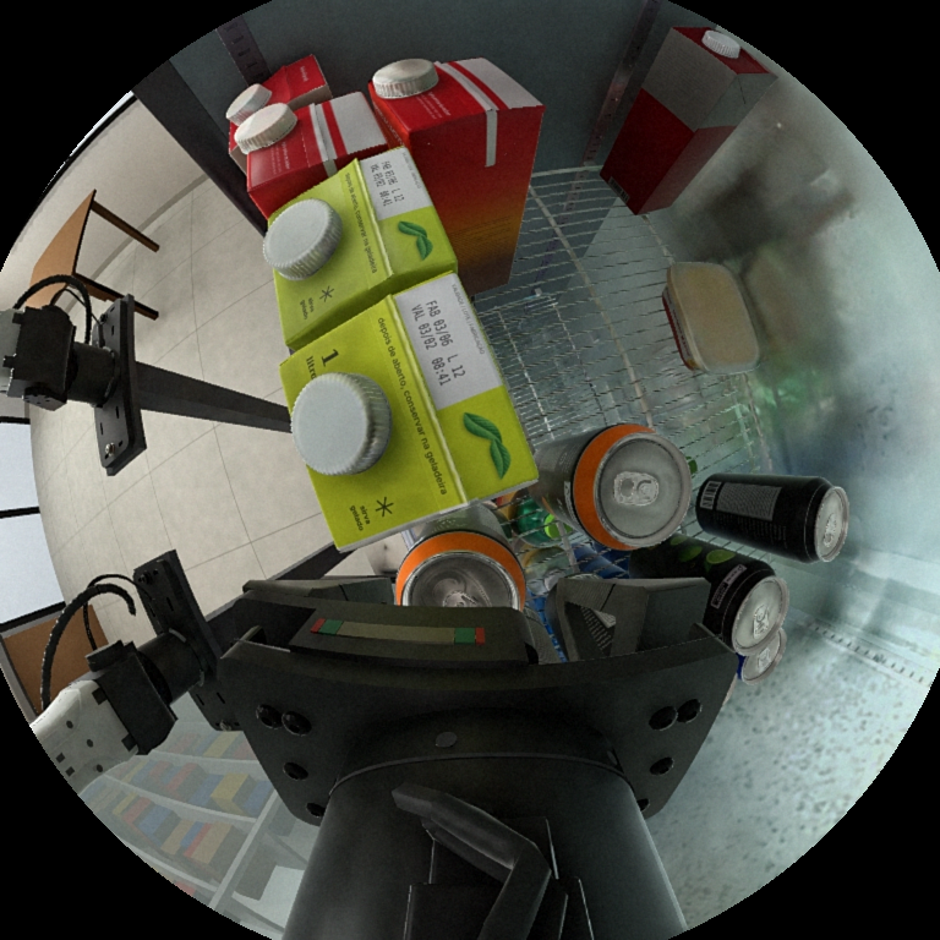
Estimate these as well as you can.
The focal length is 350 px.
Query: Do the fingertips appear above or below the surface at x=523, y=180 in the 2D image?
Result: below
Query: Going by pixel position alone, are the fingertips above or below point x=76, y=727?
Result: above
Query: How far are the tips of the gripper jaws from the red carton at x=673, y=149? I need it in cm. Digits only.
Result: 39.6
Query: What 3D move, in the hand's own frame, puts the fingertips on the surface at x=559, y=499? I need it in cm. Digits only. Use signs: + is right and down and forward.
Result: (4.7, -3.4, 4.2)
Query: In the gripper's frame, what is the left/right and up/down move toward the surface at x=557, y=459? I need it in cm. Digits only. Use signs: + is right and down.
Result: (4.9, -5.5)
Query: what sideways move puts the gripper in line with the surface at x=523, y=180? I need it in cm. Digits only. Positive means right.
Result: 2.9
